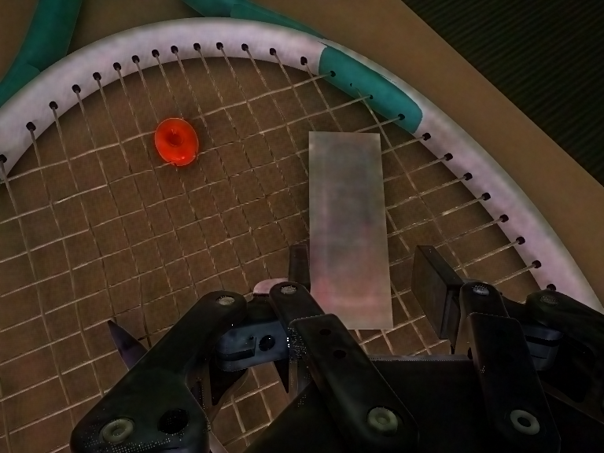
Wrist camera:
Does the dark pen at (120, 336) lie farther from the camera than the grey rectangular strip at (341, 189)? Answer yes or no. no
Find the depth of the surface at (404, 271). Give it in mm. 189
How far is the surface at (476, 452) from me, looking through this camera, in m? 0.072
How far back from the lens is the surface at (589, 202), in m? 0.207
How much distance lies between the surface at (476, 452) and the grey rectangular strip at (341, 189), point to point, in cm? 12.8
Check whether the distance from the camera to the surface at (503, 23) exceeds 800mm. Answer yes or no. yes
